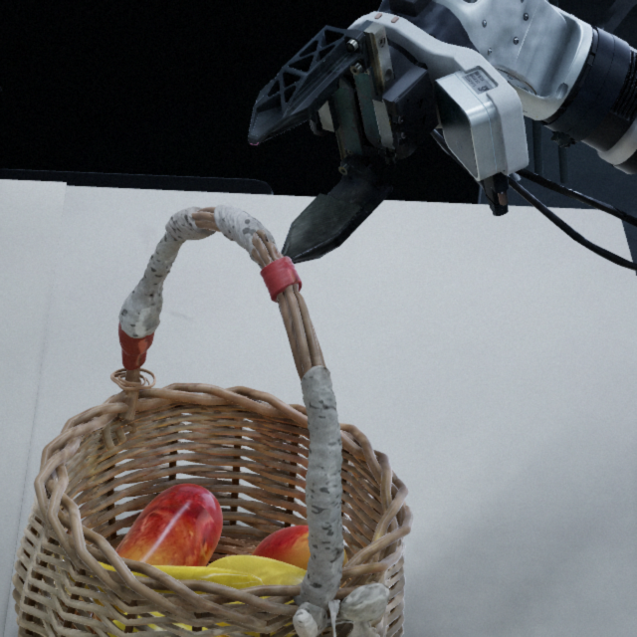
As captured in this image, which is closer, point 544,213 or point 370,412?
point 544,213

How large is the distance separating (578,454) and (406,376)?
0.422ft

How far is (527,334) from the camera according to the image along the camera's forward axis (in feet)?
5.055

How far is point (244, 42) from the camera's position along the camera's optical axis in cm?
300.7

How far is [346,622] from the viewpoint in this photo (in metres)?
1.130

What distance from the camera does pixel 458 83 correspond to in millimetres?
1126

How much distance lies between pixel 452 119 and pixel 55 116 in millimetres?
1973

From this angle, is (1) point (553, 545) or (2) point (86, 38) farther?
(2) point (86, 38)

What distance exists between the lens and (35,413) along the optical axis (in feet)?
4.677

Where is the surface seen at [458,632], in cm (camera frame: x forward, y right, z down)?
(127.3, 7.6, 17.1)

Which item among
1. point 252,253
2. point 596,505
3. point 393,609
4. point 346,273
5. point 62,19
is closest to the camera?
point 252,253

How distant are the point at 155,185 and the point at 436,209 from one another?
69.7 centimetres

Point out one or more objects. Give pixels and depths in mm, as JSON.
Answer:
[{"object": "wicker basket", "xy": [75, 456], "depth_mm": 1236}]

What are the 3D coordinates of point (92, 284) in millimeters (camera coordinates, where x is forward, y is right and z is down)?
(1560, -152, -23)

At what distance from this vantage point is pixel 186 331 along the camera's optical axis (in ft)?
4.975

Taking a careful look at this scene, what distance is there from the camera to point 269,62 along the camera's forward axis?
3023 millimetres

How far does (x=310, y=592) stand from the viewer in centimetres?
111.4

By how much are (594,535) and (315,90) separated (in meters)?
0.380
